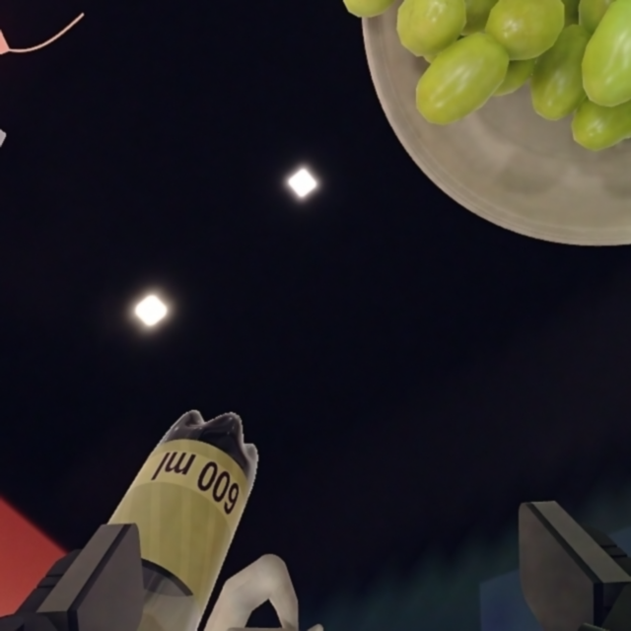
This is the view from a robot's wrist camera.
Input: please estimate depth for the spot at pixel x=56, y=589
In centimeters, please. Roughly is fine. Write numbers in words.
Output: Eleven centimetres.
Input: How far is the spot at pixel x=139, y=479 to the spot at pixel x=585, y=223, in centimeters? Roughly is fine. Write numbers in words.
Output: Twenty-six centimetres.
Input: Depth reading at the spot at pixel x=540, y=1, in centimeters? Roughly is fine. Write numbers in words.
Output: Nineteen centimetres.
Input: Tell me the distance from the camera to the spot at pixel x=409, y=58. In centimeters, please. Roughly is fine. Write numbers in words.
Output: Twenty-eight centimetres.
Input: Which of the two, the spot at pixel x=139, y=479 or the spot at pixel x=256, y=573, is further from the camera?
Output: The spot at pixel x=256, y=573.
